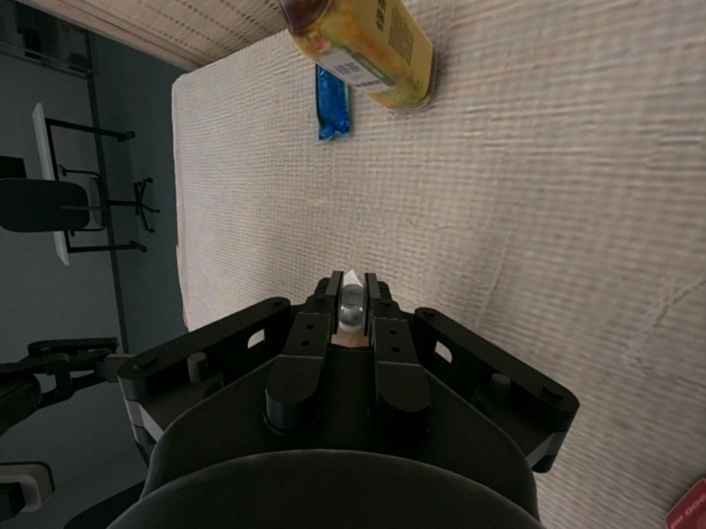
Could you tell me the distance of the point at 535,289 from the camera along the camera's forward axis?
0.253m

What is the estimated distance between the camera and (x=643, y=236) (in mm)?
205

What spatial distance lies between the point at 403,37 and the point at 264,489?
290 mm

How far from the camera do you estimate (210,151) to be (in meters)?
0.599

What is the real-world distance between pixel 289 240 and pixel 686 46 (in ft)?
1.526

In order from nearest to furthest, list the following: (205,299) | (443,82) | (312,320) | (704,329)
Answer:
1. (312,320)
2. (704,329)
3. (443,82)
4. (205,299)

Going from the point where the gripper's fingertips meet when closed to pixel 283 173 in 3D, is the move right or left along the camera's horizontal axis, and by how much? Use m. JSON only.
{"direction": "left", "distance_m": 0.122}

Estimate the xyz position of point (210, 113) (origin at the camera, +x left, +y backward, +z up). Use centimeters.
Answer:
(31.5, -57.7, 33.6)

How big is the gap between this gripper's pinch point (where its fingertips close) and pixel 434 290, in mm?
189

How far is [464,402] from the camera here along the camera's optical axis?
0.070 metres

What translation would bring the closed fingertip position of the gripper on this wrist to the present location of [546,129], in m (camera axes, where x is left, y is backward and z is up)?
(-0.173, -0.077, 0.137)

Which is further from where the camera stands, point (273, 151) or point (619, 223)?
point (273, 151)

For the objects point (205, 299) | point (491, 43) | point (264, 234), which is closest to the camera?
point (491, 43)

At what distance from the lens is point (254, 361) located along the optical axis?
0.344ft

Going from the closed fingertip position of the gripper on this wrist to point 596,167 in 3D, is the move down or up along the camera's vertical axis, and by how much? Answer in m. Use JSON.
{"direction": "up", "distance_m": 0.097}

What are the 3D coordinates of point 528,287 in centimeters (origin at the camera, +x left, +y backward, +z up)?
(-17.3, -25.7, -2.3)

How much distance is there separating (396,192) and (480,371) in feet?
0.902

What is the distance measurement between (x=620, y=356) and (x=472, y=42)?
32.2cm

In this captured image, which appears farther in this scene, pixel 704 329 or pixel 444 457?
pixel 704 329

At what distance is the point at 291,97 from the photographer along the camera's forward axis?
1.377ft

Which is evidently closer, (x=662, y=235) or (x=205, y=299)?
(x=662, y=235)

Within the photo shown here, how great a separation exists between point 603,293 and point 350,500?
0.964 feet

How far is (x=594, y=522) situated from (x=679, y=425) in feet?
0.424

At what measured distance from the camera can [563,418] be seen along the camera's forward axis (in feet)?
0.225

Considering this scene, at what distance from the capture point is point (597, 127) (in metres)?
0.213

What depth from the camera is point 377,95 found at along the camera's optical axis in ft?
0.868

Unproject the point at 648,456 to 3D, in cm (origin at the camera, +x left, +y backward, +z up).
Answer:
(-25.0, -22.0, -16.3)
